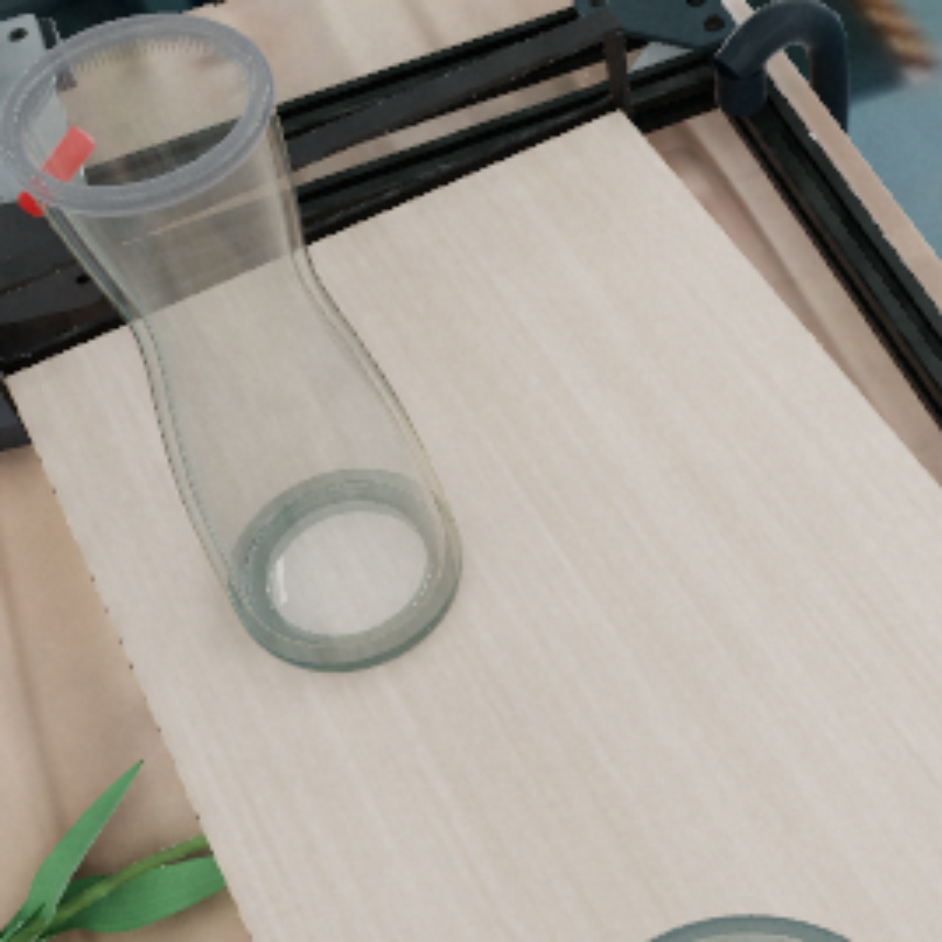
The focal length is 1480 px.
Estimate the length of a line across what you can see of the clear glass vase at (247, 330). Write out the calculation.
Real span ≈ 14.5 cm
Edges: (91, 28), (412, 647)
Apparent span = √((412 - 91)² + (647 - 28)²) = 697 px
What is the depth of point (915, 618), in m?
0.356
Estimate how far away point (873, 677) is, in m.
0.348
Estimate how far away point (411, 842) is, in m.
0.335
